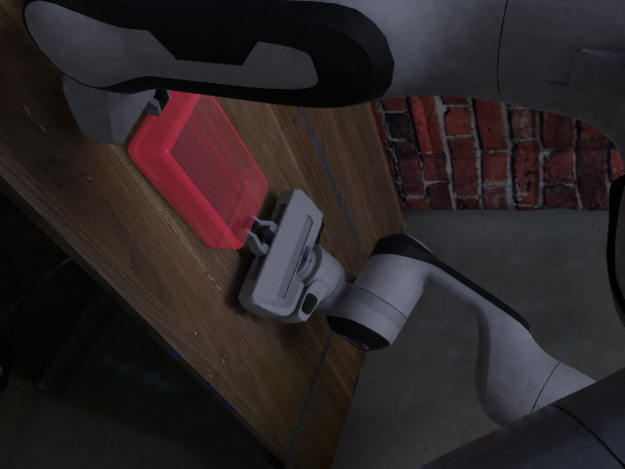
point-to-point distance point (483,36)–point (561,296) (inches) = 47.0
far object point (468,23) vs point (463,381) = point (463,381)
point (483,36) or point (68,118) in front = point (483,36)
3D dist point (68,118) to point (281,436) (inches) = 27.0
